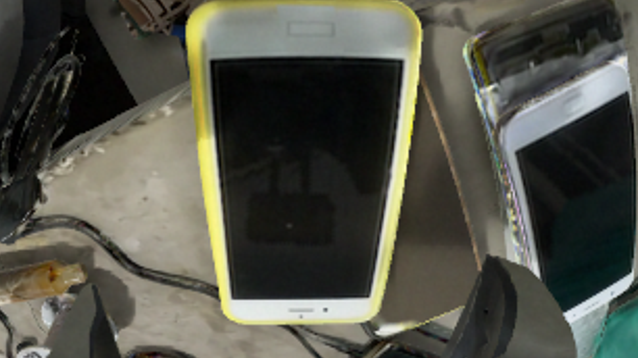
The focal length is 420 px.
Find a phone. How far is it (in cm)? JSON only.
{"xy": [261, 98], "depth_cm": 13.3}
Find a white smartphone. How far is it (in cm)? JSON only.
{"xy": [595, 155], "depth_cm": 14.8}
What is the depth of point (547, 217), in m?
0.17
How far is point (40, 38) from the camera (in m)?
0.44
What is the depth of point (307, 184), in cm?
15.1
